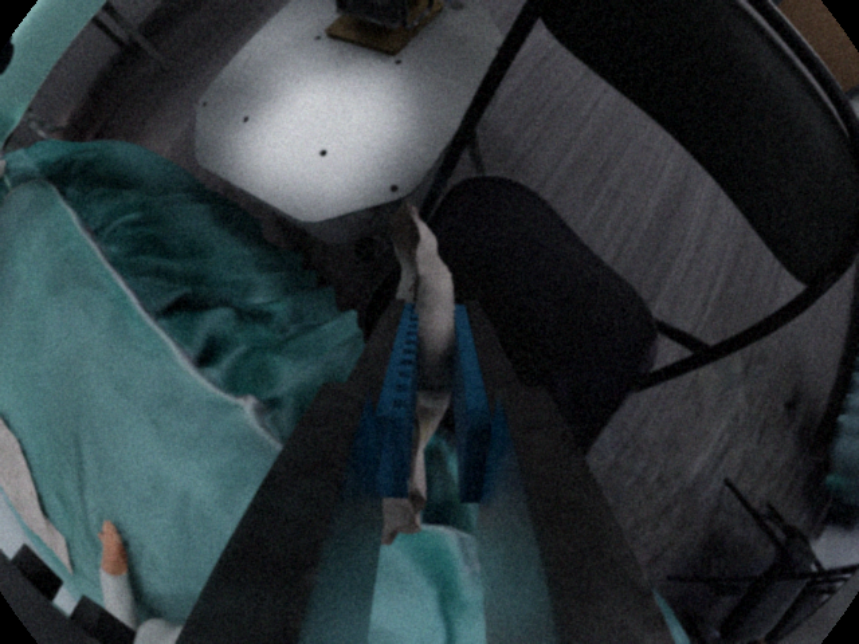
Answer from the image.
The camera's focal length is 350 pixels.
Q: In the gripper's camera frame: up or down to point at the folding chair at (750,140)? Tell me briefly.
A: Head up to aim at the folding chair at (750,140).
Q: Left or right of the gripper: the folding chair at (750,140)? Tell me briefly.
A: My answer: right.
